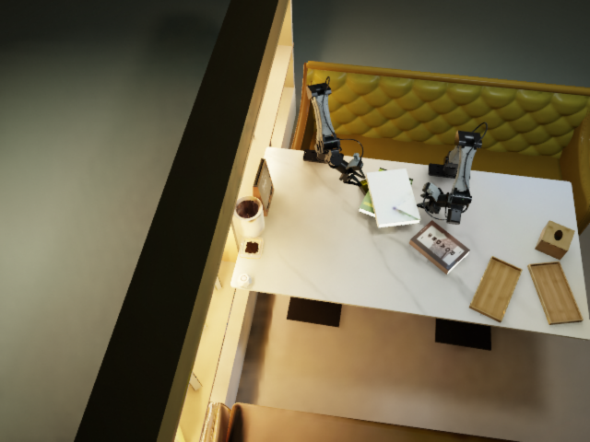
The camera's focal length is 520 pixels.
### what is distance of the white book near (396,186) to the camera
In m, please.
2.43 m

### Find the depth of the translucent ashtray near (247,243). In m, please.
2.36 m

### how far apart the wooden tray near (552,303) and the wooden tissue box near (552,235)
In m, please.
0.30 m

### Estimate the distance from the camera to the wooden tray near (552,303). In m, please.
2.19 m

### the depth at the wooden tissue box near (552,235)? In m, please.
2.27 m

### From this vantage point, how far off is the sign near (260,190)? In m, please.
2.33 m

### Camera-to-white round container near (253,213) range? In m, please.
2.42 m

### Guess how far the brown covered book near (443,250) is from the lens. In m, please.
2.30 m

